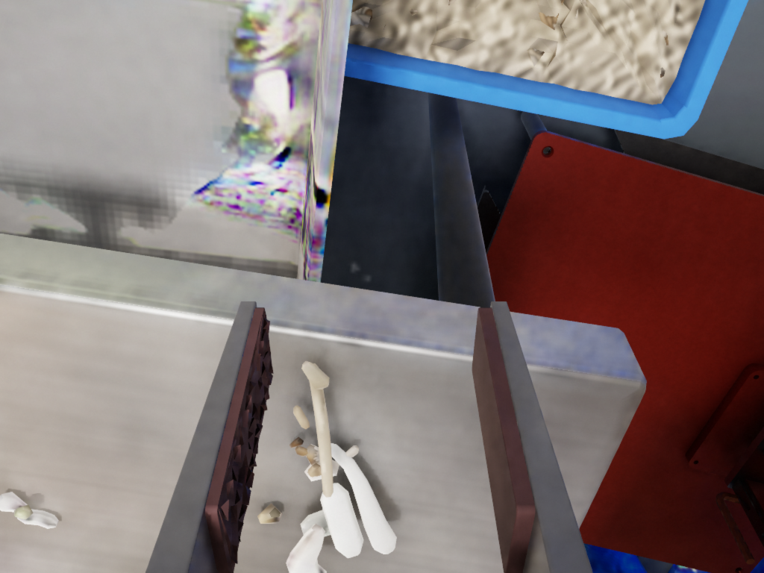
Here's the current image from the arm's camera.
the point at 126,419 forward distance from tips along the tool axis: 96 millimeters.
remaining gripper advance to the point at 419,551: 81 millimeters.
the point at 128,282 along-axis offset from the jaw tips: 117 millimeters.
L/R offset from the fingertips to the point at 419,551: 21 millimeters right.
